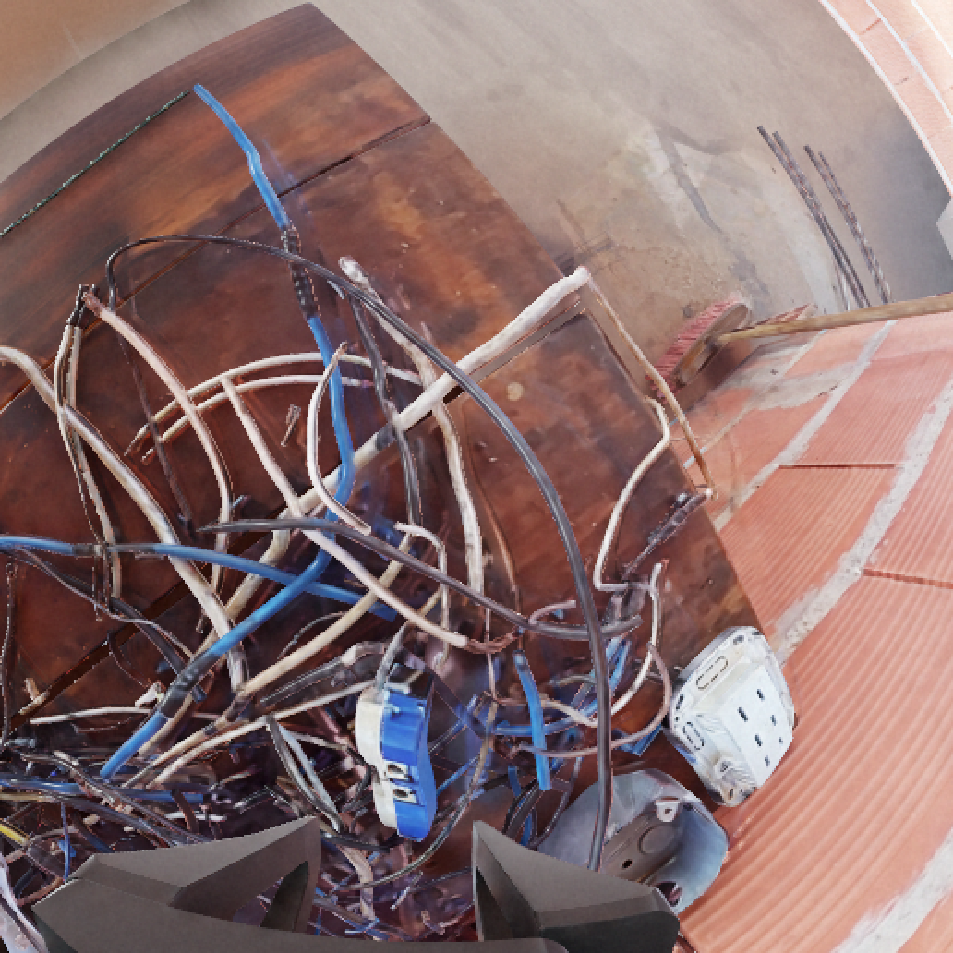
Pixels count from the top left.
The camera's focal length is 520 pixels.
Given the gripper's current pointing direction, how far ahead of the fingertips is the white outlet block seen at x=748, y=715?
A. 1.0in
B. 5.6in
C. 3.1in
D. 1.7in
C. 3.1in
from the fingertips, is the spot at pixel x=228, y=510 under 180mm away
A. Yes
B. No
A. Yes
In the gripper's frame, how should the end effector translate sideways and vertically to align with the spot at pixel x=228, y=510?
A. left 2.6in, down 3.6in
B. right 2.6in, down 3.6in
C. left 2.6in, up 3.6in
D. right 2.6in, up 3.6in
C. left 2.6in, up 3.6in
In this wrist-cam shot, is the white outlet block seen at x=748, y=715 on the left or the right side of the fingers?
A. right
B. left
A. right
